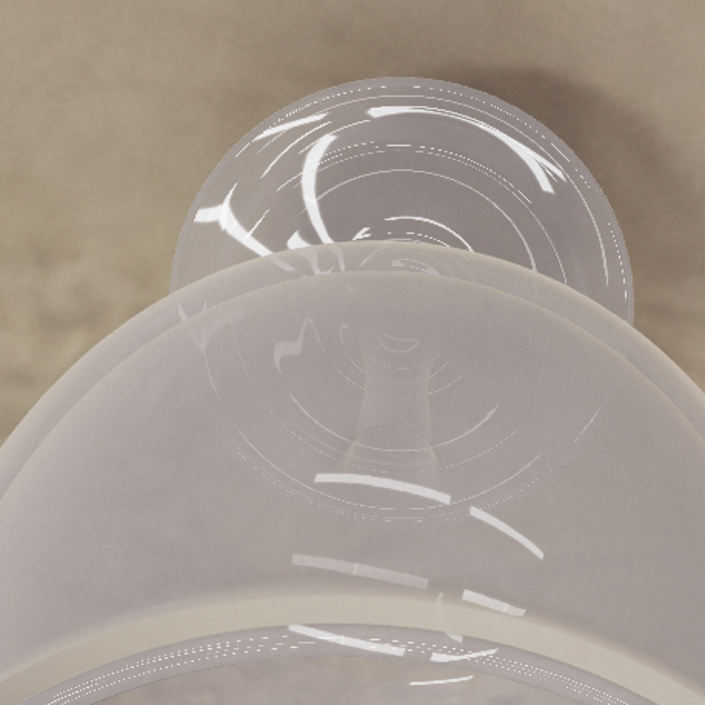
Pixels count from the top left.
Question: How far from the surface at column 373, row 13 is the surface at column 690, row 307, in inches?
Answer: about 2.8 inches

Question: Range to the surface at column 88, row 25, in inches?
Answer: about 10.8 inches

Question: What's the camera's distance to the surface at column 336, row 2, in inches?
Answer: about 10.7 inches

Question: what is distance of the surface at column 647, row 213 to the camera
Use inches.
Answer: about 10.9 inches

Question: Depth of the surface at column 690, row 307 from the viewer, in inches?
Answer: about 11.0 inches

